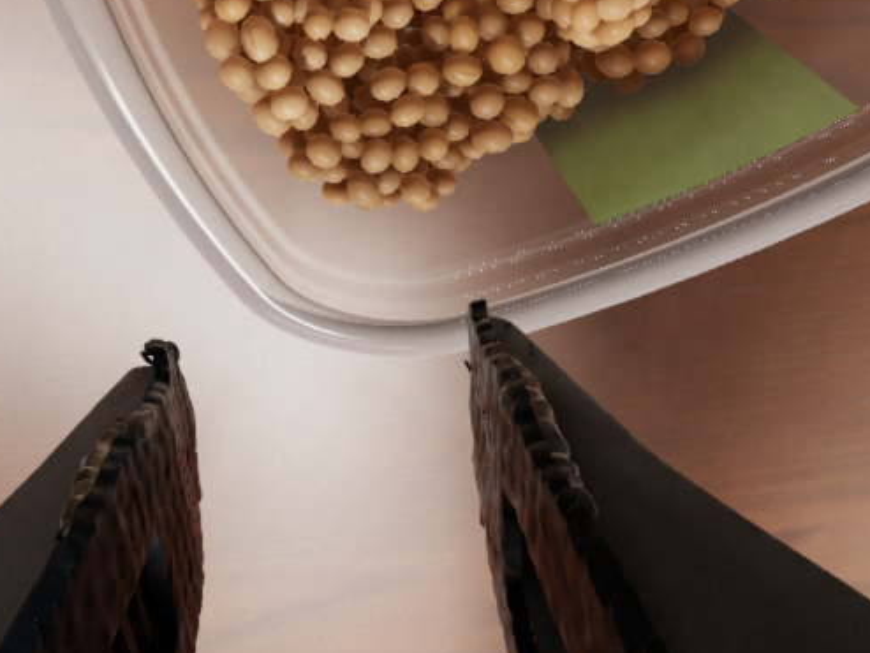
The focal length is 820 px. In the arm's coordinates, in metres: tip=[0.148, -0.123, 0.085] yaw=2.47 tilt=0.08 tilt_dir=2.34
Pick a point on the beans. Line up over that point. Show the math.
Beans: at (270, 25)
Going straight down, the gripper lands at: (284, 123)
Offset right in the image ≈ -0.001 m
Offset up in the image ≈ 0.024 m
Image right, in the arm's axes = (cos(yaw), sin(yaw)) = (cos(2.47), sin(2.47)) = (-0.783, 0.622)
Image up, in the arm's axes = (-sin(yaw), cos(yaw)) = (-0.622, -0.783)
Move = offset right · image right + offset up · image up = -0.001 · (-0.783, 0.622) + 0.024 · (-0.622, -0.783) = (-0.014, -0.019) m
Goal = tip + move = (0.148, -0.123) + (-0.014, -0.019) = (0.134, -0.142) m
Distance to move = √((-0.014)² + (-0.019)²) = 0.024 m
Lined up already (within 0.02 m)? 0.024 ≥ 0.02, so no
